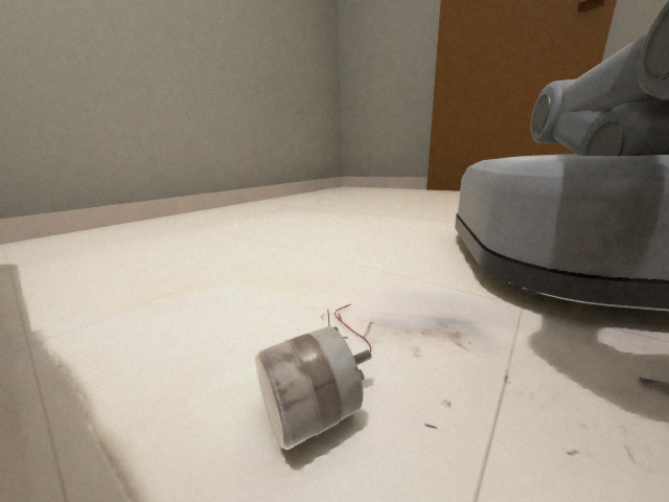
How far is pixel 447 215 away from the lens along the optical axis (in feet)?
4.18

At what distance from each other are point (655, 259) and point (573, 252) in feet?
0.31

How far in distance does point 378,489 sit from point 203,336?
1.141 ft

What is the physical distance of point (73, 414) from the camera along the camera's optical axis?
31.6 cm

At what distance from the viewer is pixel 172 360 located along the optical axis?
400 millimetres

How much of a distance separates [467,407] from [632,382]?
0.22 meters

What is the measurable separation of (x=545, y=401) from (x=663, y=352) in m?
0.23

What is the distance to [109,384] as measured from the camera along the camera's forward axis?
0.36 m

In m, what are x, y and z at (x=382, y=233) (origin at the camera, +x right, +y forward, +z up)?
(0.181, 1.024, 0.065)

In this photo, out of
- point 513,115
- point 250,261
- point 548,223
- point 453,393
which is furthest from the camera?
point 513,115

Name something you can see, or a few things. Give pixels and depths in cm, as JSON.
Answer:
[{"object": "cylindrical motor", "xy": [314, 394], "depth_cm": 24.4}, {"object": "long thin rod", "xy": [658, 385], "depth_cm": 32.8}]

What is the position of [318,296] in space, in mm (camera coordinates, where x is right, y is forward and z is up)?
(-35, 574, -98)

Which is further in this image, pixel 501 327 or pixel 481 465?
pixel 501 327

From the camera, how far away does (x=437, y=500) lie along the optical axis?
229 millimetres

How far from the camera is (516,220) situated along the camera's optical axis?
18.84 inches

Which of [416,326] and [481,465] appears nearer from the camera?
[481,465]

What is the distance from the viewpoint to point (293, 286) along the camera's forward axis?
625mm

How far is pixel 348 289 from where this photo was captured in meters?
0.60
